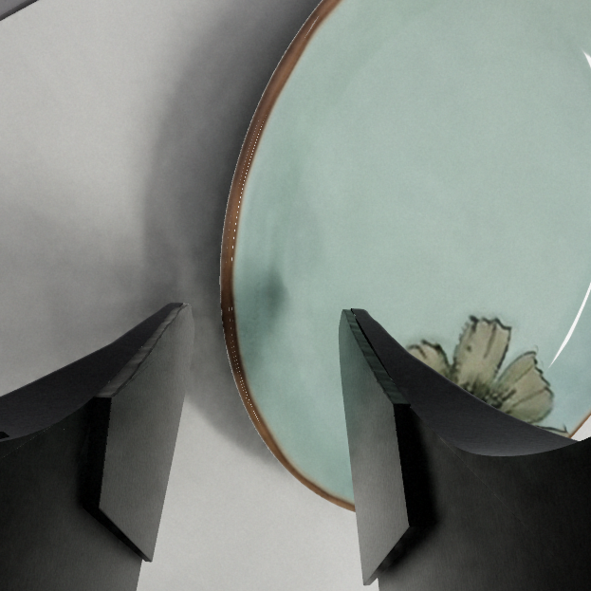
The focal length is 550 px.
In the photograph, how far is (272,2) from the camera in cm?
14.7

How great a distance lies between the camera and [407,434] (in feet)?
0.267

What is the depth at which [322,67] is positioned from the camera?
139mm

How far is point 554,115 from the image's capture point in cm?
19.8

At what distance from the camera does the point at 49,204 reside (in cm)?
13.5

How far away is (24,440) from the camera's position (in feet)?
0.205

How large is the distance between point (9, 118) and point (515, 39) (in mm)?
151

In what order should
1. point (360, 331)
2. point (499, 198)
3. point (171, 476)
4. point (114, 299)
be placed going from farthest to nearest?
point (499, 198), point (171, 476), point (114, 299), point (360, 331)

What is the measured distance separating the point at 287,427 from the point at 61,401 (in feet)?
0.302

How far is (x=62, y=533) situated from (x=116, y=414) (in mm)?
18

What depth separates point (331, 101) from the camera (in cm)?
15.0

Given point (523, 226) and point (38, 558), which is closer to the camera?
point (38, 558)

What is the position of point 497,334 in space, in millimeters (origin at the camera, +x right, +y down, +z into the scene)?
(81, 16, 219)

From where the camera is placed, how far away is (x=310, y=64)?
13.3 centimetres

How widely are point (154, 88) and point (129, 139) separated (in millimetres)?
14

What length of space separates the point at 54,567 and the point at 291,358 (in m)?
0.100

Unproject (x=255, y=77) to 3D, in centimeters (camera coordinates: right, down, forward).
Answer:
(-1.1, -5.9, 15.0)

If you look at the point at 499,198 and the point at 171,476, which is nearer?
the point at 171,476

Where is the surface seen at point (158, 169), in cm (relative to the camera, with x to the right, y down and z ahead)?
(-3.6, -3.3, 14.5)

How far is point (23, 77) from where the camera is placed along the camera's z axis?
0.125 metres

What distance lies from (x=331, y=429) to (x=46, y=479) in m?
0.123

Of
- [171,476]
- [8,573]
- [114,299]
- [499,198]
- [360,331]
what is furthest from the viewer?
[499,198]
